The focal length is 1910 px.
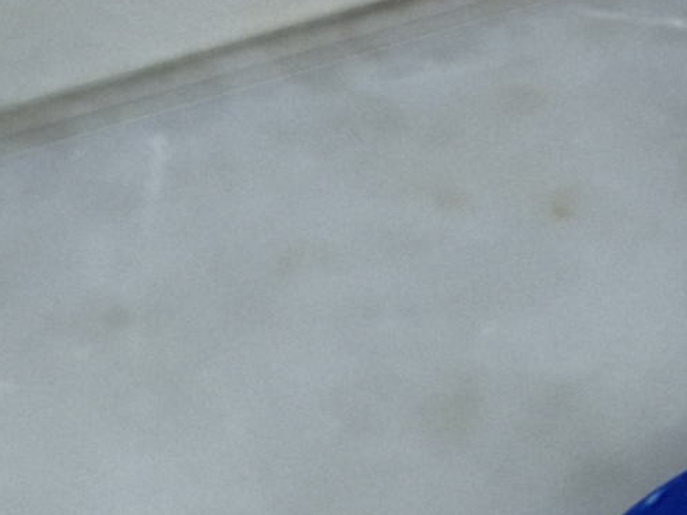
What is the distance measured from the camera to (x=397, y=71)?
277 millimetres

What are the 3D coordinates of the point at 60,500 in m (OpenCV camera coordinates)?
(-0.033, 0.029, 0.227)

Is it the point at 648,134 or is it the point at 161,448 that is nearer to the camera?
the point at 161,448

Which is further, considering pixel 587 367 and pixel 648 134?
pixel 648 134

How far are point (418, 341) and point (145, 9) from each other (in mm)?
74

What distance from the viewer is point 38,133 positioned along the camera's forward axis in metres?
0.270

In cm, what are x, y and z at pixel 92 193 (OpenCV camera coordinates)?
(-3.4, -0.9, 26.3)

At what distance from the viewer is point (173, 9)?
0.283 m

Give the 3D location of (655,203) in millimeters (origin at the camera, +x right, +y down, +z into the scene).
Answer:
(42, -7, 255)

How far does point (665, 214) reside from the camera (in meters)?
0.254

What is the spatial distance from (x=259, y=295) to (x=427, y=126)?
0.127ft

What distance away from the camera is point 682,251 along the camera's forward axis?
0.248 meters

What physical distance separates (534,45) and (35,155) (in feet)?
0.240

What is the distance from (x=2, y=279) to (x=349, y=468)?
2.22 inches

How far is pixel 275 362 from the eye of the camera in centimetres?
24.0

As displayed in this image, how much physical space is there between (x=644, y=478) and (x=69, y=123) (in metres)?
0.098

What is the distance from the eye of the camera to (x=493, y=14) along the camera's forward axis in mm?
285

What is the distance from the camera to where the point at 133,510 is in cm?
22.5

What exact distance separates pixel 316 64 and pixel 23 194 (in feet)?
0.153

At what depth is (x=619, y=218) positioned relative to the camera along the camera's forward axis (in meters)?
0.254
